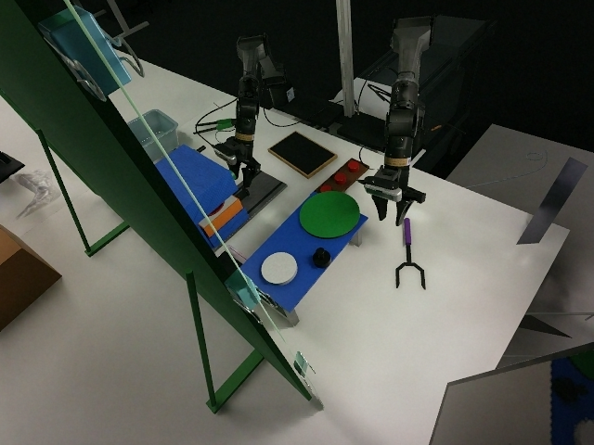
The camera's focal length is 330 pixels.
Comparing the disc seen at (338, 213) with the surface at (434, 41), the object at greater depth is the surface at (434, 41).
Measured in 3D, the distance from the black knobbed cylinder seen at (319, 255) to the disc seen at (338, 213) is 154 millimeters.
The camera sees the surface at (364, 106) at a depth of 1357 millimeters.
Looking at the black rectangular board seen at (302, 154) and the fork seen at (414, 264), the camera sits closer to the fork.
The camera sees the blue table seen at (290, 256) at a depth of 796 millimeters.
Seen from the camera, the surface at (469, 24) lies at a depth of 1541 millimeters.
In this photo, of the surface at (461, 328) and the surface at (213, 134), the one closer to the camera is the surface at (461, 328).
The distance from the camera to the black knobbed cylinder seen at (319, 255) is 750 millimeters.
